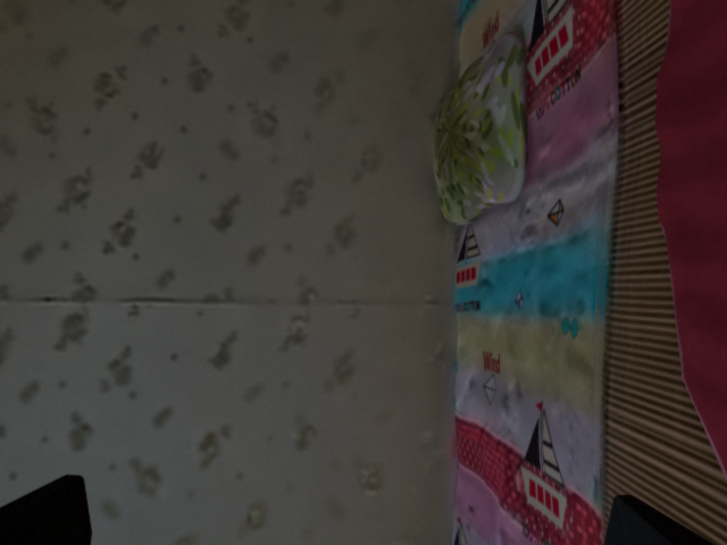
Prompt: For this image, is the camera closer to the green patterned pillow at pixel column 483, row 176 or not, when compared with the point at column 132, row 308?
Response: Yes

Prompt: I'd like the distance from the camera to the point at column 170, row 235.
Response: 1.38 metres

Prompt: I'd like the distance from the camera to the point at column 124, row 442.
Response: 1.36 metres

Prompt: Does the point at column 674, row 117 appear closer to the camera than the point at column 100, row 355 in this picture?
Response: Yes

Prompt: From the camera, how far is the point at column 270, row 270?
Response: 1.38 metres

